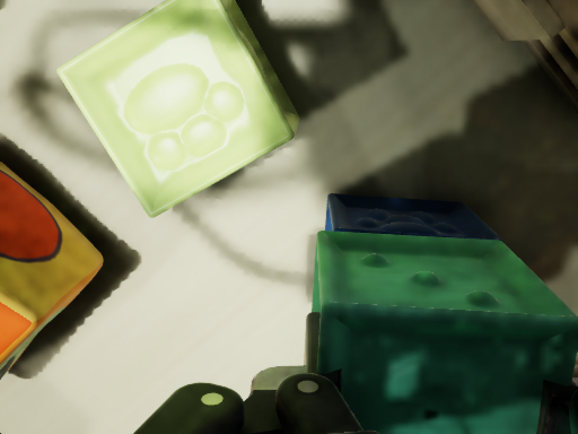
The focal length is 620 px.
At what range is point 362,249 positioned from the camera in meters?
0.172

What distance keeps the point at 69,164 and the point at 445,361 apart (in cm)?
17.4

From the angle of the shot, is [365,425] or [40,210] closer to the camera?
[365,425]

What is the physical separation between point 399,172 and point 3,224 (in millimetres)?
144

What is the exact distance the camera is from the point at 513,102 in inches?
9.16

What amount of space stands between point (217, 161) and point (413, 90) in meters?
0.086

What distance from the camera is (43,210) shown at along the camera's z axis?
0.765 ft

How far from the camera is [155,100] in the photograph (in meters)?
0.189

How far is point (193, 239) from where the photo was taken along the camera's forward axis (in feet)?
0.826

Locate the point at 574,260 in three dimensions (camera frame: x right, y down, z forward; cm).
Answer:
(11.5, 1.7, 24.8)

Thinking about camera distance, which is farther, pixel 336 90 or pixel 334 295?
pixel 336 90

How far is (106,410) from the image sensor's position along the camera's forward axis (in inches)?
10.81

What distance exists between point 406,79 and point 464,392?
0.134 meters

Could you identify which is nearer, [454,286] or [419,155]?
[454,286]

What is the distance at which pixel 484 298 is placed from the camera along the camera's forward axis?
13.9 cm

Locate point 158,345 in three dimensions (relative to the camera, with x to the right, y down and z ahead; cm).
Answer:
(-5.6, 5.5, 26.5)

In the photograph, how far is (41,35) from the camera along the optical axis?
0.233 metres
